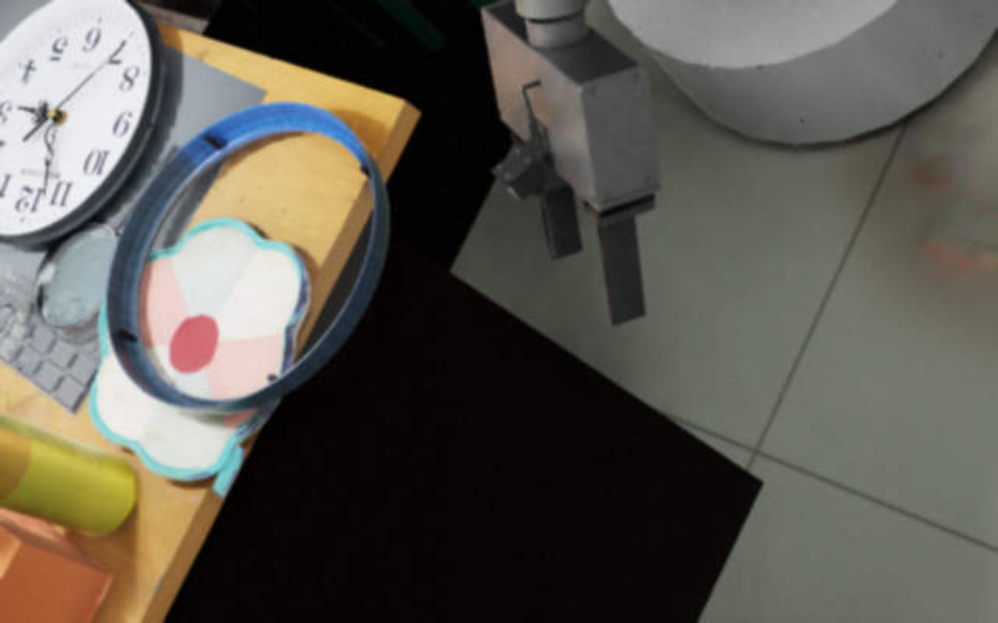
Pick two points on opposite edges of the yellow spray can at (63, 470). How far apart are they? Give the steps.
Physical span ~ 6.5 cm
Edges: (46, 521), (74, 439)
Span in the image = sqrt((74 - 46)**2 + (521 - 439)**2) = 87 px
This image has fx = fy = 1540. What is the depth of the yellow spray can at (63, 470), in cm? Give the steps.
Depth = focal length * physical span / span in the image = 1540 * 6.5 / 87 = 115.1 cm
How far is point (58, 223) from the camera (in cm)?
132.3
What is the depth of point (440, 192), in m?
2.39
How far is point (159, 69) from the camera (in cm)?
133.6
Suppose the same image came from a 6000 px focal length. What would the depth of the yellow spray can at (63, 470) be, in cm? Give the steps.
Depth = focal length * physical span / span in the image = 6000 * 6.5 / 87 = 448.3 cm
